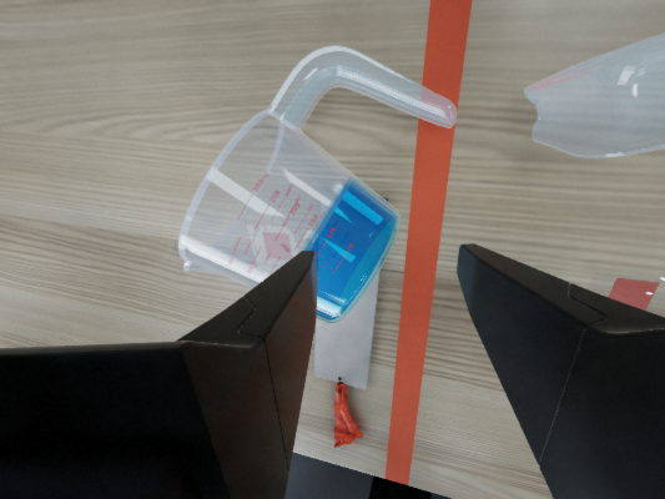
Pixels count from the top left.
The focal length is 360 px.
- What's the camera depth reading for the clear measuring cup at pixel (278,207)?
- roughly 15.6 centimetres
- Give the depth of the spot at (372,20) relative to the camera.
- roughly 18.9 centimetres
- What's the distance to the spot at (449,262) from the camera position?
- roughly 22.4 centimetres
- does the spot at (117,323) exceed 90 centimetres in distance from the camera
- nope
